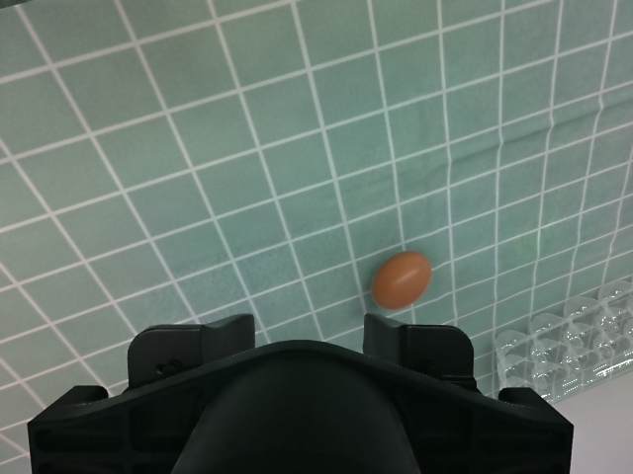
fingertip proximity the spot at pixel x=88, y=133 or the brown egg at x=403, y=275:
the brown egg at x=403, y=275
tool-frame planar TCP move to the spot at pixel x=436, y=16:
3.3 inches right; 7.5 inches up
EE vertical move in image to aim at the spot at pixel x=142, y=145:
up
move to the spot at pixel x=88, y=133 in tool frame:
5.3 inches left; 4.3 inches up; 1.7 inches forward
